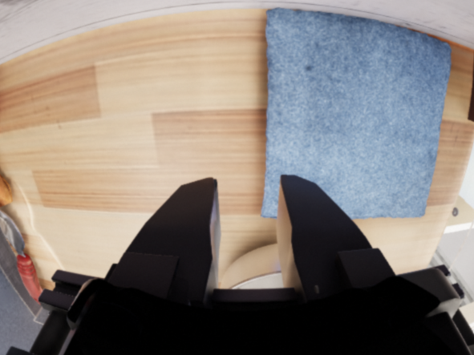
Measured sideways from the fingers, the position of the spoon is 22.2 cm left.
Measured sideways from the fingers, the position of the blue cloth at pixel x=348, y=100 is 4.9 cm right.
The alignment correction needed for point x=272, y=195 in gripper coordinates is 1.3 cm right and 1.7 cm down.
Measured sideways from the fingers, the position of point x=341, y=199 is 5.2 cm right.
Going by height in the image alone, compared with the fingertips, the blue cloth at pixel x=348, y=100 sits higher.
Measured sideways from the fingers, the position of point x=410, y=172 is 9.5 cm right.
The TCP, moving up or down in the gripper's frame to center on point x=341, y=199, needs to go 2.1 cm down.
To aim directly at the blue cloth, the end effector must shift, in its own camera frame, up.
